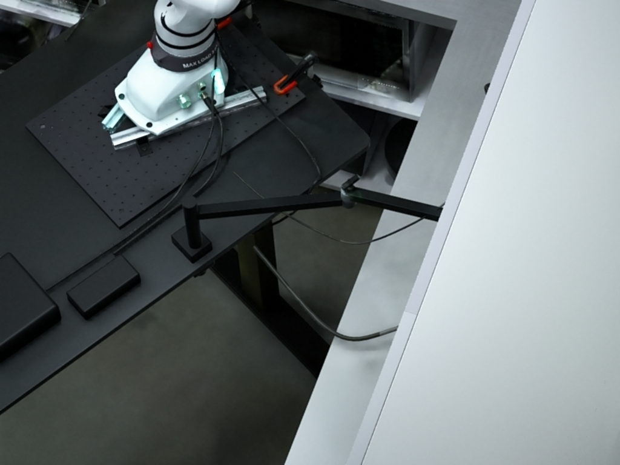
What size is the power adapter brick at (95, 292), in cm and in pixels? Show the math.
True span ≈ 13.3 cm
Endpoints: (74, 307), (133, 266)
Span in pixels = √((133 − 74)² + (307 − 266)²) = 72 px
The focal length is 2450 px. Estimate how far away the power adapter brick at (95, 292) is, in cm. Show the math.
Depth = focal length × true span ÷ span in pixels = 2450 × 13.3 ÷ 72 = 452.6 cm
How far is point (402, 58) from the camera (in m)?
5.15
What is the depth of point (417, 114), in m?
5.28
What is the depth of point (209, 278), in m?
5.67
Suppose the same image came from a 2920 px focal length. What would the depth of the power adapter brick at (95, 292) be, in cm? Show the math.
Depth = focal length × true span ÷ span in pixels = 2920 × 13.3 ÷ 72 = 539.4 cm
